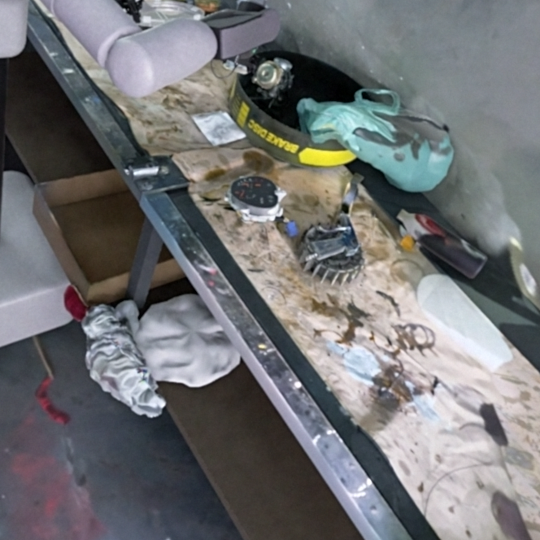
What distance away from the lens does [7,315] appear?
1711 mm

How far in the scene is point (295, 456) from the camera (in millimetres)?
1552

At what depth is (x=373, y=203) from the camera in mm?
1537

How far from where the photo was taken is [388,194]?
1.58 m

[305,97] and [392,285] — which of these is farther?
[305,97]

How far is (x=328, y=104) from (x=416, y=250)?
0.43 meters

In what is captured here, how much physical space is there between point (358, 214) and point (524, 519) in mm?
718

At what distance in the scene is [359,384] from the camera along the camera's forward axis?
1.17m

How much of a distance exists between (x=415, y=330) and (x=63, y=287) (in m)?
0.98

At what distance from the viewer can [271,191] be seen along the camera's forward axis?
52.05 inches

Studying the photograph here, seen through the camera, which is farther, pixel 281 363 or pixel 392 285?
pixel 392 285

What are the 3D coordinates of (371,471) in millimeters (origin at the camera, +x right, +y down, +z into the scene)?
(165, 325, 1052)

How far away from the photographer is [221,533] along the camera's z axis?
1.73m

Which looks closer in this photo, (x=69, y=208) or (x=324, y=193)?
(x=324, y=193)

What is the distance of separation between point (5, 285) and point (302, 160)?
851 millimetres

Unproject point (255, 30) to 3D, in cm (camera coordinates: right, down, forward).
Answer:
(-2.5, -42.3, 109.0)

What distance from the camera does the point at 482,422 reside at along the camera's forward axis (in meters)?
1.20

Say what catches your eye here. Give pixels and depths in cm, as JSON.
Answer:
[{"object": "white rag", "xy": [191, 344], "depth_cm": 158.5}, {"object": "green plastic bag", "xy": [413, 146], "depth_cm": 145.9}, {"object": "silver carburettor", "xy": [275, 73], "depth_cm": 154.9}, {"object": "dark bottle", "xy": [468, 262], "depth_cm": 142.4}]
